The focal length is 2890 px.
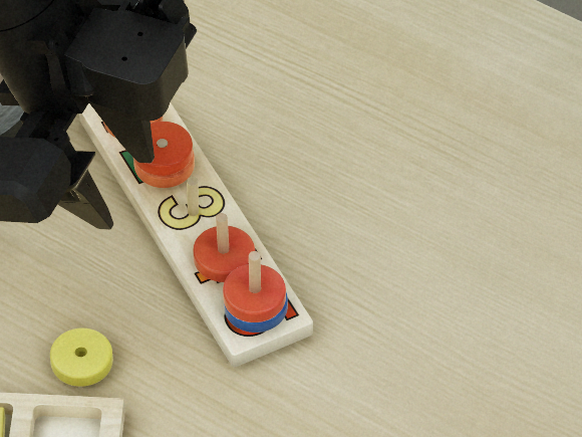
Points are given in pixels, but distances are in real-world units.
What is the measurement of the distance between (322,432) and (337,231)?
0.483 ft

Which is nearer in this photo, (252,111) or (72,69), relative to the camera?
(72,69)

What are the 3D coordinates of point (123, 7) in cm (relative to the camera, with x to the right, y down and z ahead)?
(-9.3, -11.8, 161.4)

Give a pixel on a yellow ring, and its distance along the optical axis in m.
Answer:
(79, 362), 1.675 m

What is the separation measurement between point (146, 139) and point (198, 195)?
0.168ft

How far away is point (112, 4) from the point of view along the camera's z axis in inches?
65.60

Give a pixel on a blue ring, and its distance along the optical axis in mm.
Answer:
(264,326), 1681 mm

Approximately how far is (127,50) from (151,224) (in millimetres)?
173

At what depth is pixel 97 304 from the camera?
5.624ft

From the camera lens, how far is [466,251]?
5.709ft

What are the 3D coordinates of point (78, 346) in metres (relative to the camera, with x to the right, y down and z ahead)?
(-0.124, 0.074, 1.682)

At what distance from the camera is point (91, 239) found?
1.745m

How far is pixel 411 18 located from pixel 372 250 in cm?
19.1

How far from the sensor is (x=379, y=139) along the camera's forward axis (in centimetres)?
179.5

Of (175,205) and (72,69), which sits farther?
(175,205)

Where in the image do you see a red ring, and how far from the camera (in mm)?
(247, 300), 1674 mm

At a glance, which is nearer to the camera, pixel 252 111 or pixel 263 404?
pixel 263 404

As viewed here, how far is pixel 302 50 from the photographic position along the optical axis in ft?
6.039

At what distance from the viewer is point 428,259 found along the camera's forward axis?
5.696 ft

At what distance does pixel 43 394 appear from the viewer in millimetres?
1674
